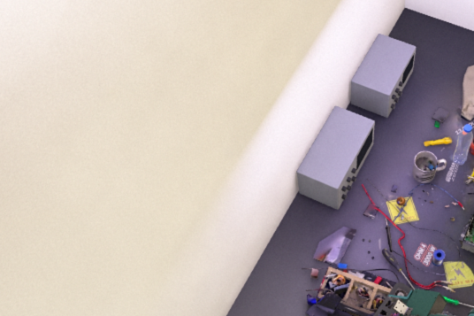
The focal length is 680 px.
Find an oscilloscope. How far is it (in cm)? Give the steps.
Pixel: (354, 133)
Endpoints: (313, 200), (356, 114)
Size in pixels = sqrt((356 - 313)^2 + (200 - 114)^2) = 96 px
Real size ≈ 34.5 cm
Depth = focal length * real size / size in pixels = 680 * 34.5 / 96 = 244.4 cm
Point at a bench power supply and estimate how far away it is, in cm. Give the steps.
Pixel: (386, 80)
Endpoints: (365, 109), (398, 40)
Size in pixels = sqrt((398 - 365)^2 + (109 - 40)^2) = 76 px
Real size ≈ 29.5 cm
Depth = focal length * real size / size in pixels = 680 * 29.5 / 76 = 263.9 cm
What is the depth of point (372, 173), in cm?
253.0
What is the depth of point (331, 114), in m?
2.477
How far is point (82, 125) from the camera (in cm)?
114.3
